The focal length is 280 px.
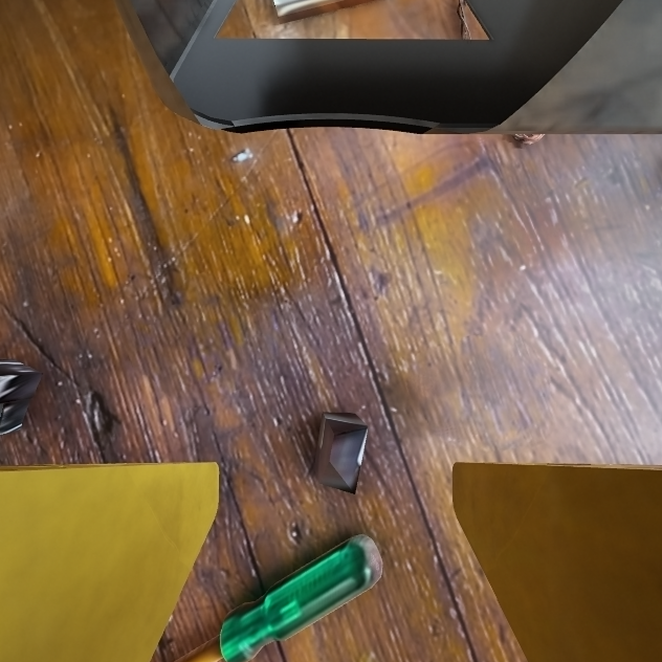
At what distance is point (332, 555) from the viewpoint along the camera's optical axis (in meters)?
0.118

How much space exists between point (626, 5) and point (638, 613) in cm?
6.0

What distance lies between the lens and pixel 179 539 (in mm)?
62

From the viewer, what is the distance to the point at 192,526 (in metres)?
0.067

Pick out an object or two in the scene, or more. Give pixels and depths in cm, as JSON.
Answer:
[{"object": "green handled screwdriver", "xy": [290, 613], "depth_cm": 11.0}, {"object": "dark faceted block", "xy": [338, 449], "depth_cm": 10.4}]

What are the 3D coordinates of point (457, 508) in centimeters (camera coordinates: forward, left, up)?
(7.9, -3.6, -5.1)

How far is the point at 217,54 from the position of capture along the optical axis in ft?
0.057

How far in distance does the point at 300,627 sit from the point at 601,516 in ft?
0.416

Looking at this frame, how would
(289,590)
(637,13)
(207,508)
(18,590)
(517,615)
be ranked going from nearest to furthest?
(637,13) < (18,590) < (517,615) < (207,508) < (289,590)

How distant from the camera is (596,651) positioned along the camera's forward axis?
40 mm

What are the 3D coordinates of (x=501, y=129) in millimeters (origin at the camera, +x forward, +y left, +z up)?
(13, -8, 10)

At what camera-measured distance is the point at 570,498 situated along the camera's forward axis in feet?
0.144

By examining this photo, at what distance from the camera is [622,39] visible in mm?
11

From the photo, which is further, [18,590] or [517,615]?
[517,615]

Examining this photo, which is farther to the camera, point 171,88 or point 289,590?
point 289,590

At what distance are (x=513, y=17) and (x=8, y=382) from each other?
0.186 m

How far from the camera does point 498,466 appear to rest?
0.201ft

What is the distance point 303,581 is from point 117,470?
110 millimetres
